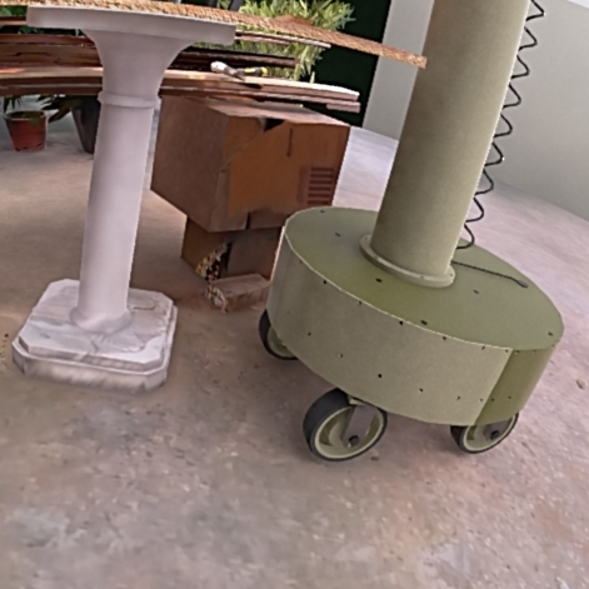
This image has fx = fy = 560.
Give the depth of the dark board near 21,48 relative to the camera.
Answer: About 0.995 m.
Let me know the depth of the white pedestal near 74,344.
Answer: About 1.045 m.
If you stretched a string from the white pedestal near 74,344 straight to the spot at pixel 213,274, how long would it be?
Answer: About 0.554 m.
